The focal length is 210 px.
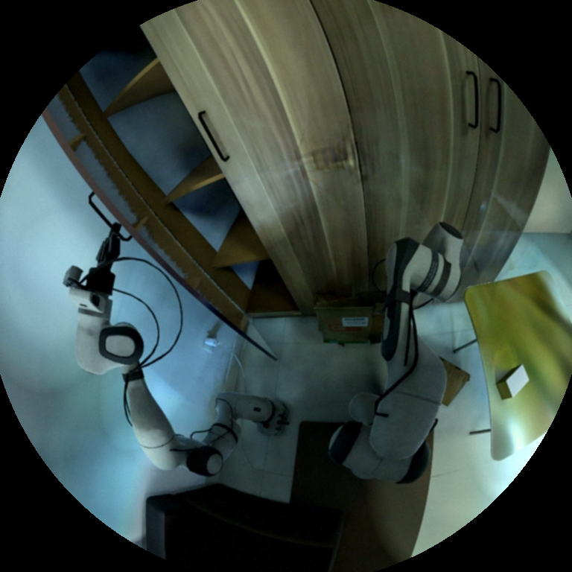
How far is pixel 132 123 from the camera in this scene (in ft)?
1.647

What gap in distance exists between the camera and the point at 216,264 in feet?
3.513

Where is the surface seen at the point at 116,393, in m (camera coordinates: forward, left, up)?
(0.492, 0.610, -0.388)

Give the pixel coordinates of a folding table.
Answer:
(515,309)

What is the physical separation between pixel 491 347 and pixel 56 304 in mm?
1407

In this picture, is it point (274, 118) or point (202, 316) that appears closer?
point (274, 118)

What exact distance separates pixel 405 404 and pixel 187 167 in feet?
3.997

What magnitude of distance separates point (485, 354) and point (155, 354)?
4.080 feet

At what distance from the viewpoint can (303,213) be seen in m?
0.654

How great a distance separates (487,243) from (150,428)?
4.353 feet

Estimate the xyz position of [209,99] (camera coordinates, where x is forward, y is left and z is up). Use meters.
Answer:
(0.353, 0.198, 0.484)

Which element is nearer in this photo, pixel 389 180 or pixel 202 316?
pixel 389 180

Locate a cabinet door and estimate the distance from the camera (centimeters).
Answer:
[157,245], 49.7 centimeters

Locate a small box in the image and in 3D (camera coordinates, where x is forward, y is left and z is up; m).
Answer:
[497, 383], at (0.349, -0.675, -0.312)

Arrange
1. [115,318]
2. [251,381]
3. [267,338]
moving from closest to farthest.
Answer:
[115,318] < [251,381] < [267,338]

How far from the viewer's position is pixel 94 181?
0.864 ft

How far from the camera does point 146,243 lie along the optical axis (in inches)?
16.61

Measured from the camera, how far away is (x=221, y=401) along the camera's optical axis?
714 mm

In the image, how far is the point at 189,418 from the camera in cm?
79.8

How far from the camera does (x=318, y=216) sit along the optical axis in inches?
25.83
